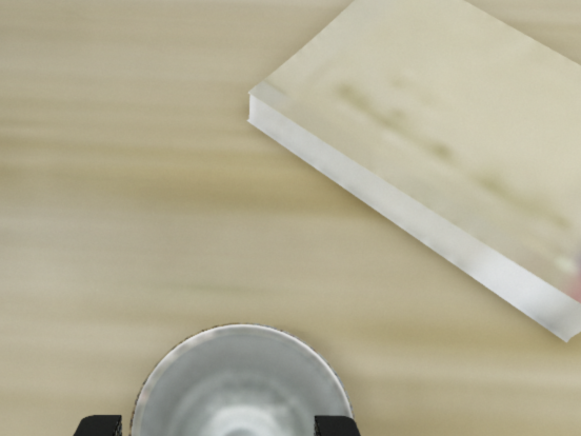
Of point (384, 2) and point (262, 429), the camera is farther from point (384, 2).
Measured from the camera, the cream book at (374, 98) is 14 inches away.
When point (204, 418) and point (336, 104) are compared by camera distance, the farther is point (336, 104).
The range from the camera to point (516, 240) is 12 inches.
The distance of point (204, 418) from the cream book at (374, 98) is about 7 inches.
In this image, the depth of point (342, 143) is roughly 13 inches.
